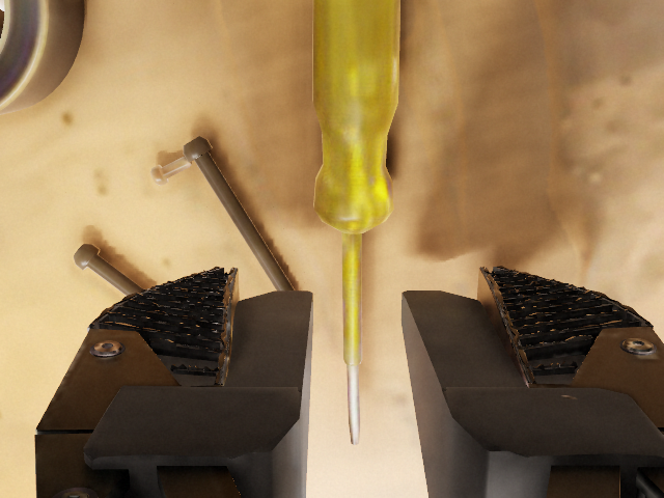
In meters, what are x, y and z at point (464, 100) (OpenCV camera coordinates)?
(0.030, -0.034, 0.178)

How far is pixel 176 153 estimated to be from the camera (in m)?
0.197

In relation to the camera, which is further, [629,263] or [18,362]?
[18,362]

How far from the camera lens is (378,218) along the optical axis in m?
0.174

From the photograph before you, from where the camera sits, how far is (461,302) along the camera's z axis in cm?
16.7

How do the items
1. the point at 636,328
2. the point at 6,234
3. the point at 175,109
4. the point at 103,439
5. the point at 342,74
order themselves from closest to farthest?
1. the point at 103,439
2. the point at 636,328
3. the point at 342,74
4. the point at 175,109
5. the point at 6,234

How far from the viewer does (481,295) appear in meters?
0.166

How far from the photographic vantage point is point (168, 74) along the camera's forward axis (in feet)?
0.627

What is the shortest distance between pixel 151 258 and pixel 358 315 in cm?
5.9

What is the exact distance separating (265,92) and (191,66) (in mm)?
19

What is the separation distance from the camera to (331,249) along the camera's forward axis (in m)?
0.196

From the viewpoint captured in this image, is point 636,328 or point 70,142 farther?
point 70,142

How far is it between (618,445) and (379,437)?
0.117m

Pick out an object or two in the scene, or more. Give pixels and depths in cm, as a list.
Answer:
- short screw [176,166]: 19.4 cm
- yellow handled screwdriver [368,30]: 16.0 cm

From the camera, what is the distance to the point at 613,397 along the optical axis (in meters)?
0.111

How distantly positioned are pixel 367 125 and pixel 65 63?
7.8cm

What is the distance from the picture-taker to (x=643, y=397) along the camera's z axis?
112 millimetres

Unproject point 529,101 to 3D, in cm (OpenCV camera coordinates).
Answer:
(4.4, -3.3, 17.5)
